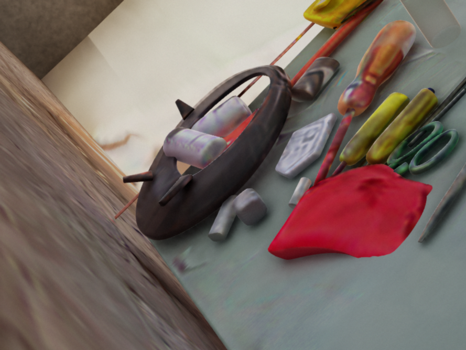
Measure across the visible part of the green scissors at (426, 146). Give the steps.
Physical size: about 5.5 cm
Edges: (393, 172), (450, 129)
Apparent size = sqrt((450 - 393)^2 + (172 - 129)^2) = 71 px
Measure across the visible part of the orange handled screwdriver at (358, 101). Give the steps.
Physical size: about 2.6 cm
Edges: (343, 92), (367, 107)
Apparent size = sqrt((367 - 343)^2 + (107 - 92)^2) = 28 px
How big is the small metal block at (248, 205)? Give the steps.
Physical size: about 3.0 cm
Edges: (239, 194), (259, 219)
Apparent size = sqrt((259 - 239)^2 + (219 - 194)^2) = 32 px
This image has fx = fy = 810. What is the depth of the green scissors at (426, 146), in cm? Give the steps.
Depth = focal length * physical size / apparent size = 810 * 5.5 / 71 = 62.7 cm
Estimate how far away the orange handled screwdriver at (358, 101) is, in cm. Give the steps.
Depth = focal length * physical size / apparent size = 810 * 2.6 / 28 = 75.2 cm
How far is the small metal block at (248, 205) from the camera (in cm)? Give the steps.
Depth = focal length * physical size / apparent size = 810 * 3.0 / 32 = 75.9 cm
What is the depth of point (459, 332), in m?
0.503
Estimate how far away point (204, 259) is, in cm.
75.3
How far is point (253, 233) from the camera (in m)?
0.728
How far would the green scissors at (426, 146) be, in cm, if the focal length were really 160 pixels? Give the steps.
Depth = focal length * physical size / apparent size = 160 * 5.5 / 71 = 12.4 cm
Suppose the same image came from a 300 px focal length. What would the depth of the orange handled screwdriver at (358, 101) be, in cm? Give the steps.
Depth = focal length * physical size / apparent size = 300 * 2.6 / 28 = 27.9 cm
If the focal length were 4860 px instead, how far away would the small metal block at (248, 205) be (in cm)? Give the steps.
Depth = focal length * physical size / apparent size = 4860 * 3.0 / 32 = 455.6 cm
